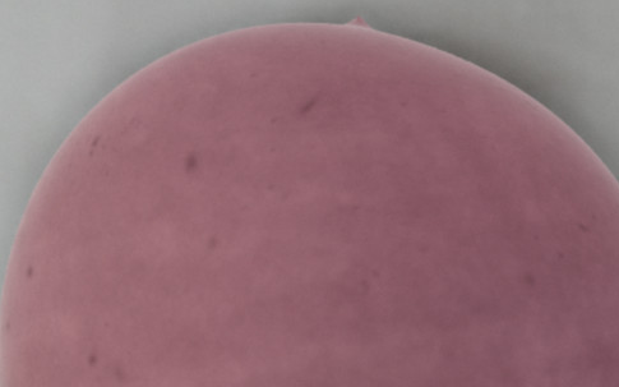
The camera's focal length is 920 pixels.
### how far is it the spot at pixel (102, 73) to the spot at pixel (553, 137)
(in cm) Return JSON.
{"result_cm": 6.6}

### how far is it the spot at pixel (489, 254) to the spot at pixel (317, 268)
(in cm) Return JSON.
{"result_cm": 1.3}

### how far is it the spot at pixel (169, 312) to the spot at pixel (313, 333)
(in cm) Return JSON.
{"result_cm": 1.2}

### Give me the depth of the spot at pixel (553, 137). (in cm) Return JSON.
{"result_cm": 8.0}

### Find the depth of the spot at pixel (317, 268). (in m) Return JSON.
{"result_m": 0.068}

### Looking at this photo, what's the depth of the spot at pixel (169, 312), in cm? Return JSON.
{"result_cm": 7.2}

